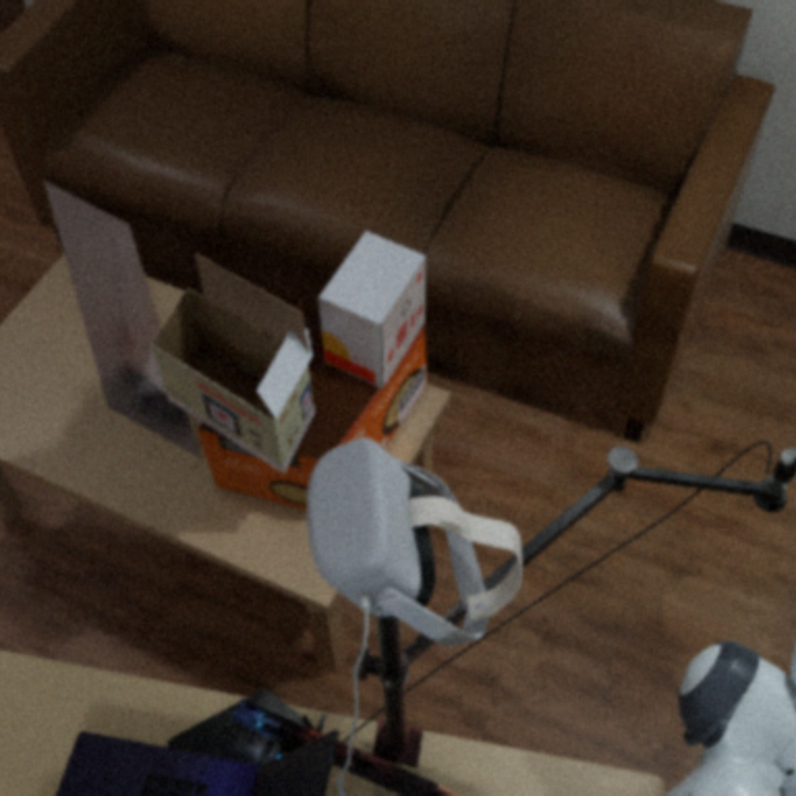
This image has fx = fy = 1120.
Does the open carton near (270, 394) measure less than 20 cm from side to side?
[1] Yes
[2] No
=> 2
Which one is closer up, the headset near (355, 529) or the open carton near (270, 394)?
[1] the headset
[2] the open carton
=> 1
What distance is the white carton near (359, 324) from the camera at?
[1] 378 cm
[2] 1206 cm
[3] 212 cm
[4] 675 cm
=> 3
